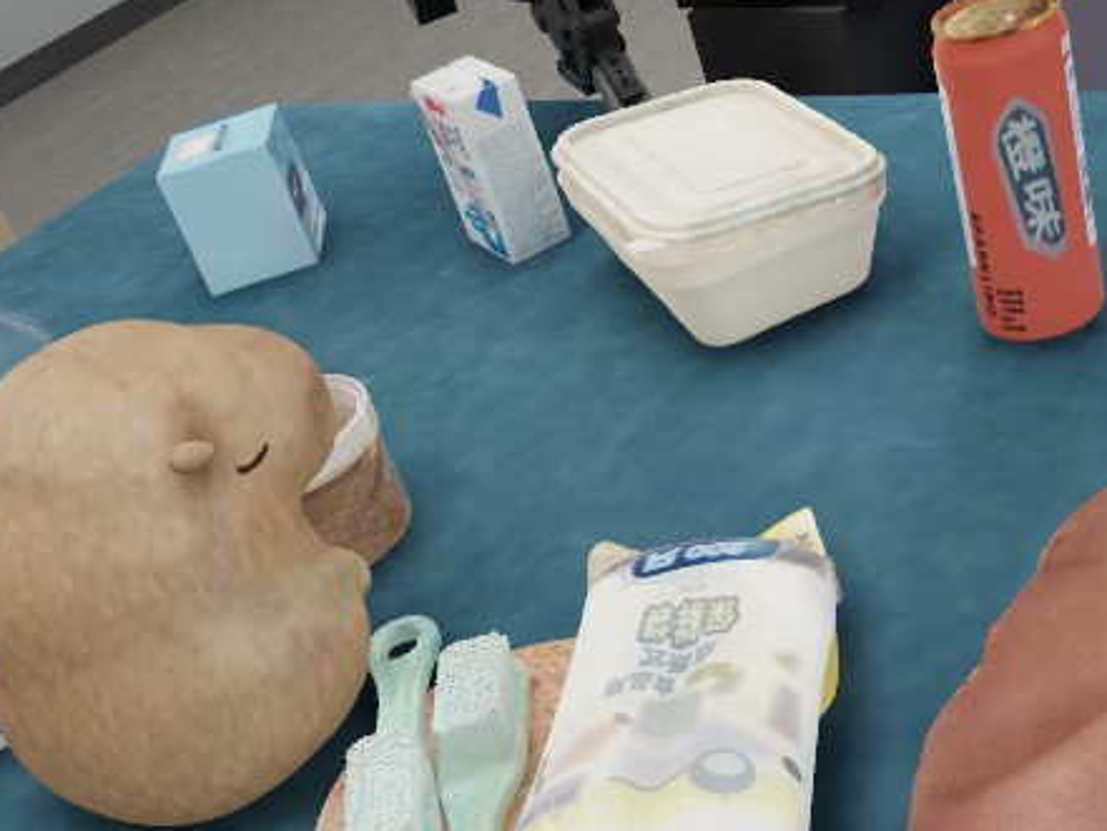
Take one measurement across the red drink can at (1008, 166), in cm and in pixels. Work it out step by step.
Physical size ≈ 5.5 cm
Edges: (953, 174), (1083, 156)
Size in the image = √((1083 - 953)² + (174 - 156)²) = 131 px
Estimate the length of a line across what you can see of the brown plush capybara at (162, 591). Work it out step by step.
Physical size ≈ 18.5 cm
Edges: (104, 323), (212, 818)
Size in the image = √((212 - 104)² + (818 - 323)²) = 507 px
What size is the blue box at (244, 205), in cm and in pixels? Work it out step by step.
Physical size ≈ 10.6 cm
Edges: (209, 125), (275, 275)
Size in the image = √((275 - 209)² + (275 - 125)²) = 164 px
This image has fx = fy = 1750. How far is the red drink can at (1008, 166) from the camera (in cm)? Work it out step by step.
Distance = focal length × physical size / size in the image = 1750 × 5.5 / 131 = 73.5 cm
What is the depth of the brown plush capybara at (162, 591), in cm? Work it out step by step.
Distance = focal length × physical size / size in the image = 1750 × 18.5 / 507 = 63.9 cm
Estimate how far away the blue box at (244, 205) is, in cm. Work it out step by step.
Distance = focal length × physical size / size in the image = 1750 × 10.6 / 164 = 113.1 cm
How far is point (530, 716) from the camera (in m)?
0.661
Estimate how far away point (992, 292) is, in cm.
77.7
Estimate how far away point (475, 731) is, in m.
0.626
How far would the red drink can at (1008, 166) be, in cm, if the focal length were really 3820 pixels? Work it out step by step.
Distance = focal length × physical size / size in the image = 3820 × 5.5 / 131 = 160.4 cm
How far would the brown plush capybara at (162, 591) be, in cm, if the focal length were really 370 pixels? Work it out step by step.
Distance = focal length × physical size / size in the image = 370 × 18.5 / 507 = 13.5 cm
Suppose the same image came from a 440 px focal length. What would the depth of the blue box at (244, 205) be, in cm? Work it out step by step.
Distance = focal length × physical size / size in the image = 440 × 10.6 / 164 = 28.4 cm
